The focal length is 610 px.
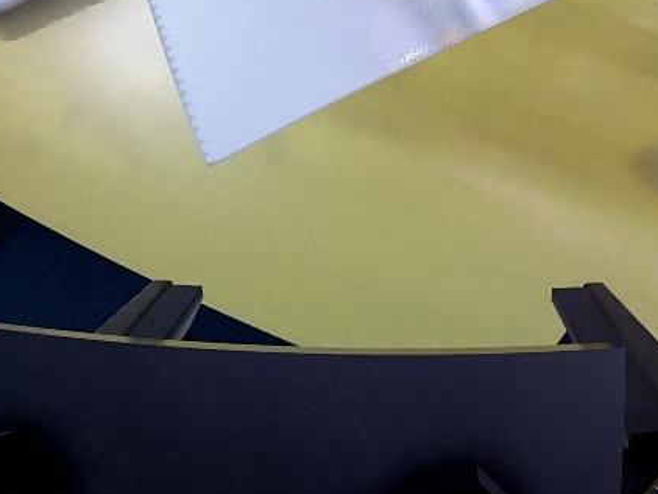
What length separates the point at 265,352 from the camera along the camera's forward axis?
19mm

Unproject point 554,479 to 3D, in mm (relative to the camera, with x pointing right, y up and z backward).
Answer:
(7, -8, -18)

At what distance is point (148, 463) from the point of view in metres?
0.02

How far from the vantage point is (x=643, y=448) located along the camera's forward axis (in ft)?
0.26

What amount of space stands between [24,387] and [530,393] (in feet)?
0.06

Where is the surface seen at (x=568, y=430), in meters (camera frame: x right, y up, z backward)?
(0.008, -0.006, -0.018)

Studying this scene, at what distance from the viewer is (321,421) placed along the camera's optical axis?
0.75 inches

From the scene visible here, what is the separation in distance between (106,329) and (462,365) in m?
0.11

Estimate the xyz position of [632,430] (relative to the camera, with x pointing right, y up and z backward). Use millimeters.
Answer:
(43, -28, -78)

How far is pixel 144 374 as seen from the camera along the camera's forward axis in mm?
20

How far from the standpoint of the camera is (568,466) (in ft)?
0.06

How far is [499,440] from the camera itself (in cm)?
1.8

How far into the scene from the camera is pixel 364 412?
0.02 metres

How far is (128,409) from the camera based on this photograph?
0.065ft

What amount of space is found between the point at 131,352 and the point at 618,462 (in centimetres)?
1.7
